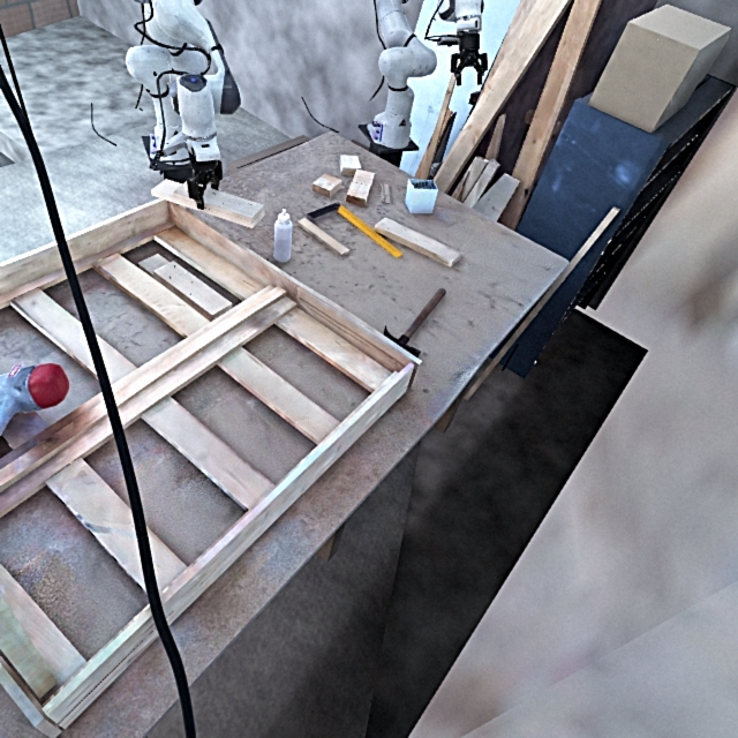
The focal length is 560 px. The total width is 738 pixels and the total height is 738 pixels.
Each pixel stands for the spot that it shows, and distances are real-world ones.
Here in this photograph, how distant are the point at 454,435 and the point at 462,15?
176.5 centimetres

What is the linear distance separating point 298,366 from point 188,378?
0.304 meters

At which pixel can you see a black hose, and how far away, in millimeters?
(87,322), 1136 millimeters

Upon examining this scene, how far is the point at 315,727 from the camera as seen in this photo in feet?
6.117

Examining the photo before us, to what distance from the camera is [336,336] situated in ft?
5.309

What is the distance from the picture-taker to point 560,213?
2285mm

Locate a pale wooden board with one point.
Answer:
[416, 245]

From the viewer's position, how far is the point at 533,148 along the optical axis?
254.2 cm

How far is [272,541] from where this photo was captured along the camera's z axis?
122.4 centimetres

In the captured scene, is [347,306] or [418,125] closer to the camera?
[347,306]

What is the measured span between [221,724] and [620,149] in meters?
2.404

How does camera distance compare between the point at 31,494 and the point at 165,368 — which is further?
the point at 165,368

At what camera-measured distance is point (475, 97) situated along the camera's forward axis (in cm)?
268.6

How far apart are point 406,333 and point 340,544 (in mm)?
1043

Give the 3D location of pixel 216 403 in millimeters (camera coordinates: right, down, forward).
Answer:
(-395, 88, 1441)

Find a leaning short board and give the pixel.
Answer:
(505, 188)

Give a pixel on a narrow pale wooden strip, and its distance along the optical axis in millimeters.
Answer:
(309, 225), 2007 millimeters

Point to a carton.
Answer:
[638,66]

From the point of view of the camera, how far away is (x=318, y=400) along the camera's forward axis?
4.929 ft

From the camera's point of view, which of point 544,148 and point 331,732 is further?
point 544,148

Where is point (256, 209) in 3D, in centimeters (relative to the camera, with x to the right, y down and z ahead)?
(-32.7, -46.4, 162.3)

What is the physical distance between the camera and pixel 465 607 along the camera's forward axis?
7.266ft
